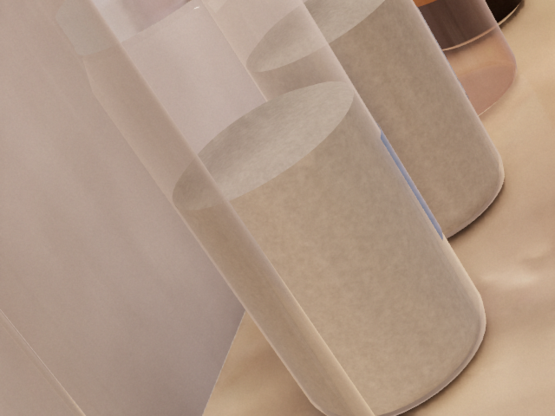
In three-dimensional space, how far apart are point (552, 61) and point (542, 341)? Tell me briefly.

Best guess: 195 mm.

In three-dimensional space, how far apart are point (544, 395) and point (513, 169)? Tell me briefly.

Best guess: 137 mm.

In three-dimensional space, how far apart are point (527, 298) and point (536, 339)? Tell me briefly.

Best guess: 23 mm.

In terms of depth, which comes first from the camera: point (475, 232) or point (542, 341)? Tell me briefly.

point (542, 341)

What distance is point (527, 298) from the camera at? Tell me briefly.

About 367 mm.

